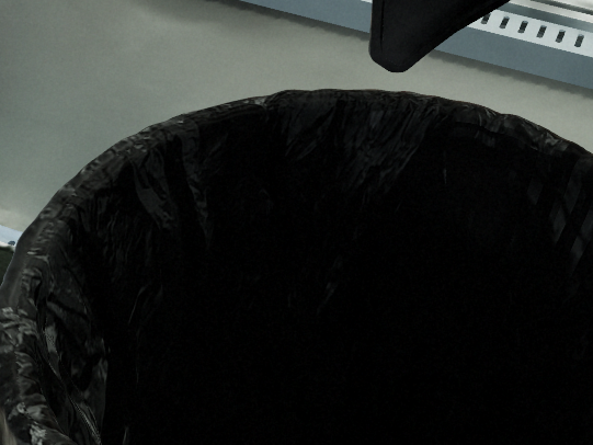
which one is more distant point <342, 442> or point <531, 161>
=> point <342, 442>
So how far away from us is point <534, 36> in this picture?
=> 111.3 cm
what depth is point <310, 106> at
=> 56.0 cm
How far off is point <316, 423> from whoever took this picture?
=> 62.2 cm
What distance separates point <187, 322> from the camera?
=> 56.7 cm
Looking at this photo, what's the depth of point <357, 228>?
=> 58.2 cm
